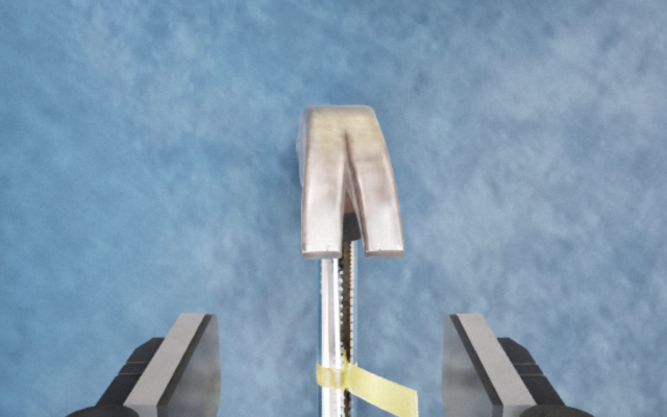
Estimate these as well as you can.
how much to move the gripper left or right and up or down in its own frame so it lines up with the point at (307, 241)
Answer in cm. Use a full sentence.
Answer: To center the point at (307, 241) on the tool axis, the gripper moves 0.5 centimeters to the left and 2.2 centimeters up.
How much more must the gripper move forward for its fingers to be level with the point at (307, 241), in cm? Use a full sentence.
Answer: The point at (307, 241) lies ahead of the gripper tips, along the gripper axis, by 1.5 centimeters.
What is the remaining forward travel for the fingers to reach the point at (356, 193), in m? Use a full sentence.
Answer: The fingertips would come level with the point at (356, 193) after a forward move of 0.025 meters.
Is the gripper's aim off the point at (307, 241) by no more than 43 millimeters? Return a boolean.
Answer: True
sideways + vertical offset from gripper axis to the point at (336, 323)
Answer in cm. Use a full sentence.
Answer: To line the gripper up with the point at (336, 323) in its own frame, it should move 0.1 centimeters to the right and 1.7 centimeters down.
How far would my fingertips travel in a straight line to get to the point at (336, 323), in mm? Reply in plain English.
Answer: Straight-line range from the fingertips to the point at (336, 323): 59 millimeters.
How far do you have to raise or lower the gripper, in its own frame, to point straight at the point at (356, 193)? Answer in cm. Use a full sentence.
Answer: The up/down offset of the point at (356, 193) from the tool axis, in the gripper's own frame, is 3.1 centimeters up.
